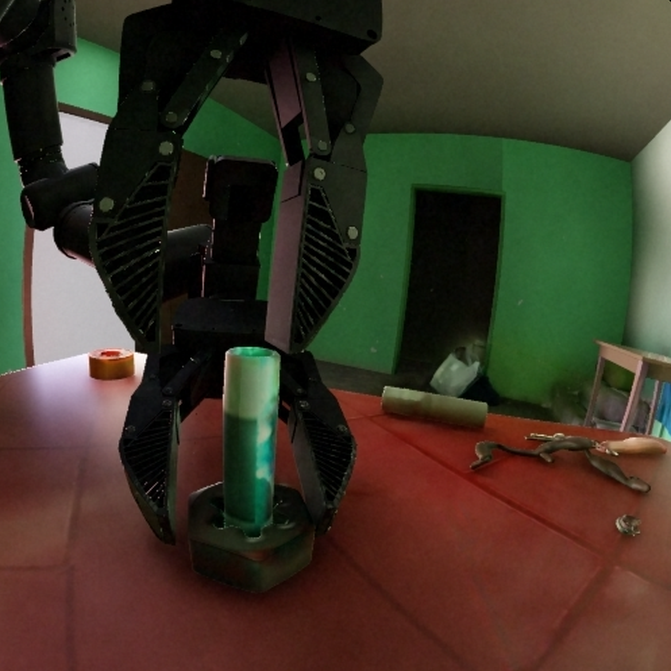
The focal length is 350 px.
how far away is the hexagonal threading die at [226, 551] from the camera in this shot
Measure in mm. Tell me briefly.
Roughly 108 millimetres from the viewpoint.
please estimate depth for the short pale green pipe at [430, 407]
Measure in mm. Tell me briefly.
Somewhere near 323 millimetres.
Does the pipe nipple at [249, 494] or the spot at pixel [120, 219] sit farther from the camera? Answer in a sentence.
The more distant is the pipe nipple at [249, 494].
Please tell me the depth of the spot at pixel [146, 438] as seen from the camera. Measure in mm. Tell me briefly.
Maybe 134 millimetres.
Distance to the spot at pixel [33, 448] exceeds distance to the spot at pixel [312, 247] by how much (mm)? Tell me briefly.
Roughly 52 millimetres farther from the camera.
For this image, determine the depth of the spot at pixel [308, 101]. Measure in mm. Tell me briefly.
Around 104 millimetres.
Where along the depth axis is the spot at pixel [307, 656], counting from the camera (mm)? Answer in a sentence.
It's about 83 millimetres away.
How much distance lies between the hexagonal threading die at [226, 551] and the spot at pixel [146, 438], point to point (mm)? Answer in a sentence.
The distance is about 61 millimetres.
